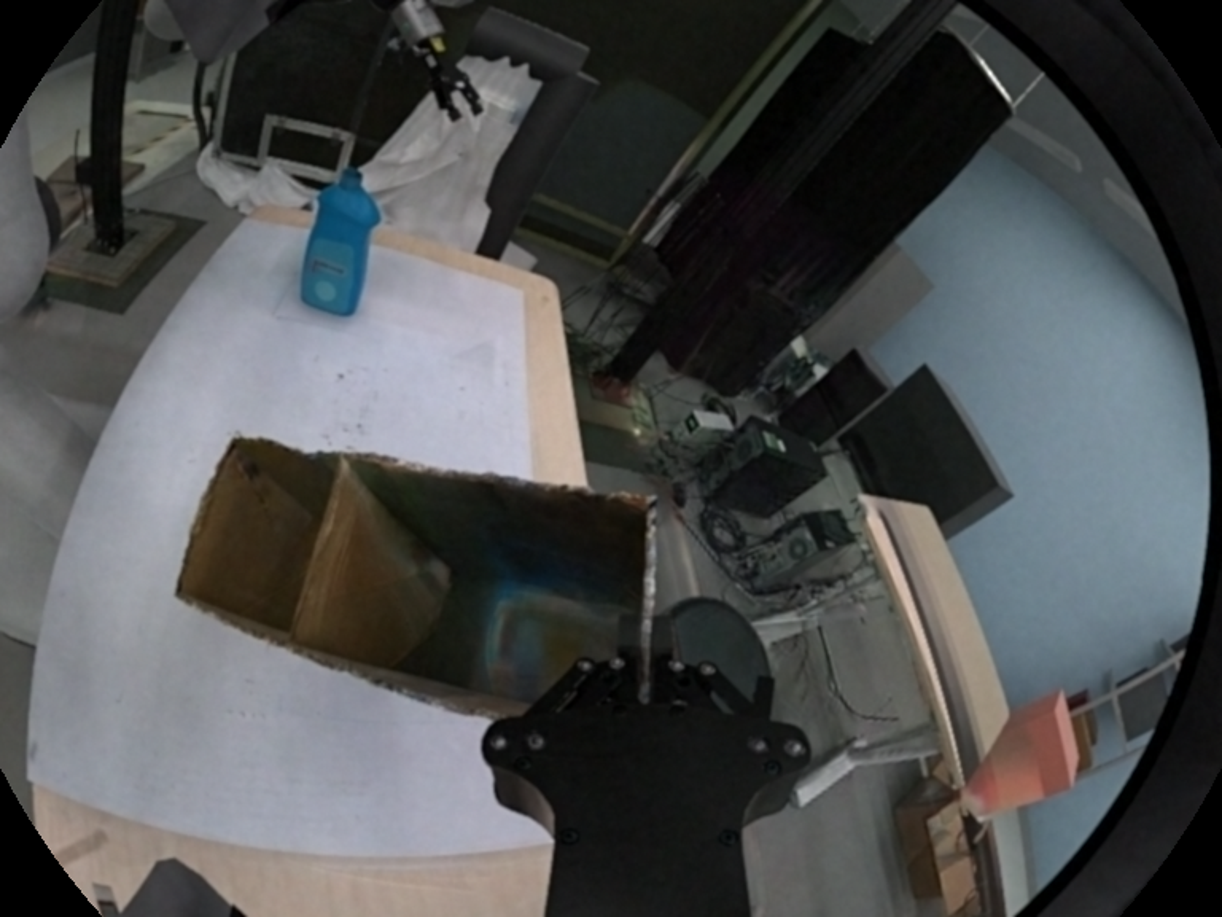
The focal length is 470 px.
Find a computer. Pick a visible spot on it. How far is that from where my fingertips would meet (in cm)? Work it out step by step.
Where the fingertips would meet: at (643, 630), depth ≈ 17.3 cm
Computer: at (756, 446), depth ≈ 159.8 cm
Forward = object depth − fingertip depth = 159.8 − 17.3 = 142.5 cm
Right of the fingertips ≈ 49.7 cm
Down from the fingertips ≈ -10.8 cm
Total distance = √(forward² + right² + down²) = √(142.5² + 49.7² + (-10.8)²) = 151.3 cm
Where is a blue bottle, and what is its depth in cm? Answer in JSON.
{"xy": [350, 234], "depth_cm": 43.8}
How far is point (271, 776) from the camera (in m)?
0.239
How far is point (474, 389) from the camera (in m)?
0.586
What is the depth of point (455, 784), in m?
0.317
